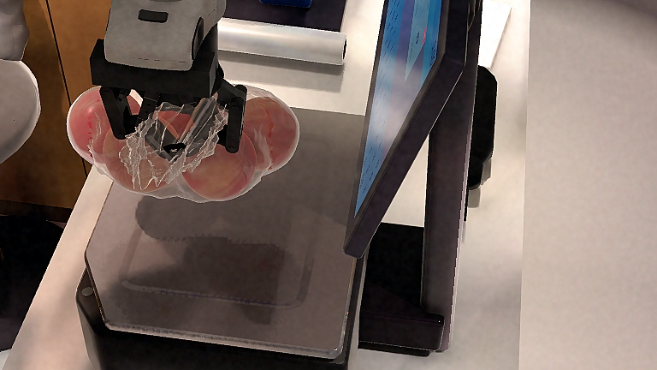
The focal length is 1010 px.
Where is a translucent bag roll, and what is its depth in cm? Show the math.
Location: (260, 57)
Opposite edges: (277, 84), (284, 25)
Apparent size = sqrt((284 - 277)^2 + (84 - 25)^2) = 59 px
Physical size ≈ 9.3 cm
Distance = focal length * physical size / apparent size = 1010 * 9.3 / 59 = 159.2 cm
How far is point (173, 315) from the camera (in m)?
1.046
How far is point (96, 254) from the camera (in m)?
1.100
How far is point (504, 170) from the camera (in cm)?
141.1
